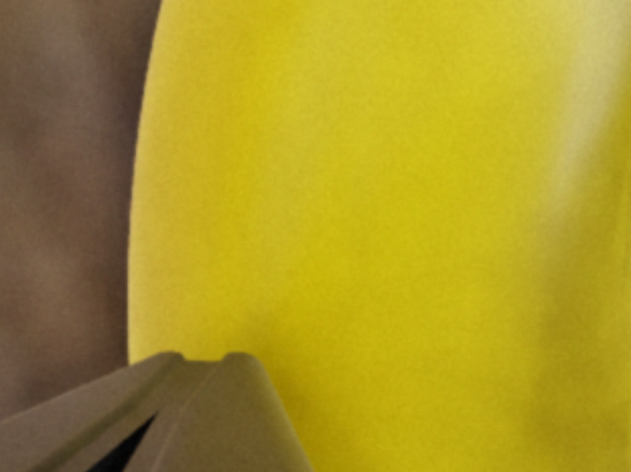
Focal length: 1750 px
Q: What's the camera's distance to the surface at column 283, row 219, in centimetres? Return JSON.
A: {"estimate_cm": 9.5}
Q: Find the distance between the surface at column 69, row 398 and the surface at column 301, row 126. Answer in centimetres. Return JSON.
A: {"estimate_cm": 2.5}
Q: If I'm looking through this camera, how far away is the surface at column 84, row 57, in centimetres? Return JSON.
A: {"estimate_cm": 12.2}
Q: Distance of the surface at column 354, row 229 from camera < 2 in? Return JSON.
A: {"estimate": false}
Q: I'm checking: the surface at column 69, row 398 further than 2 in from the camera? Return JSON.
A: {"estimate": true}
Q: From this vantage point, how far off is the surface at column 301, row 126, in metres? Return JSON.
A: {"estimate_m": 0.094}
